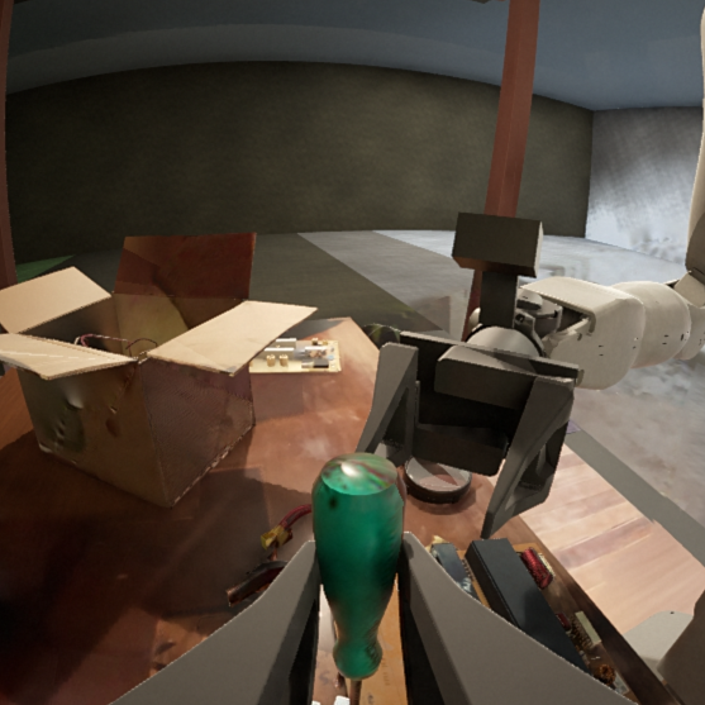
The brown cardboard box at (174, 387) to point (137, 496), how far (millimeters)? Leave out the unit.
155
What depth would a depth sensor at the camera report for the green screwdriver at (370, 508) (millimeters)? Leave out the unit.
85
I'd like to know which is nearer the camera: point (594, 366) or the brown cardboard box at (174, 387).
point (594, 366)
Camera distance of point (481, 375) (millimeters)? Leave out the unit.
216
Using depth, how far is the green screwdriver at (370, 508) from point (481, 375) (millimeters)? Leave out the unit.
145
Which is nearer to us in this shot, point (482, 382) or point (481, 336)?
point (482, 382)
Is the separation between point (137, 496) and the camera under 300 millimetres? (yes/no)
No
nearer the camera? point (132, 394) or point (248, 266)
point (132, 394)
